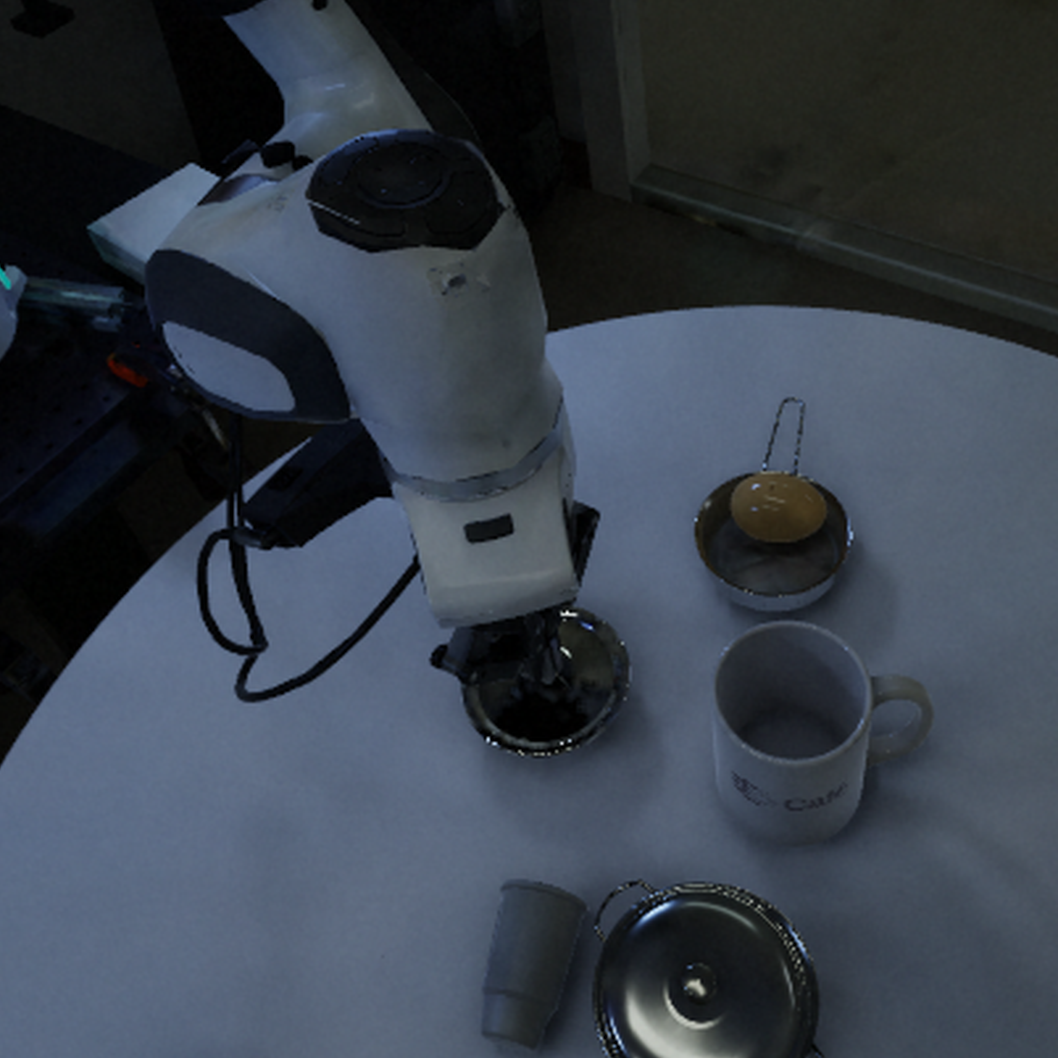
Q: Teleop here, how wide is the white mug at <798, 730> so I can set the jaws? Give it in meters. Round it.
A: ~0.10 m
Q: Say the depth of the white mug at <798, 730>. Give it in meters. Round it.
A: ~0.68 m
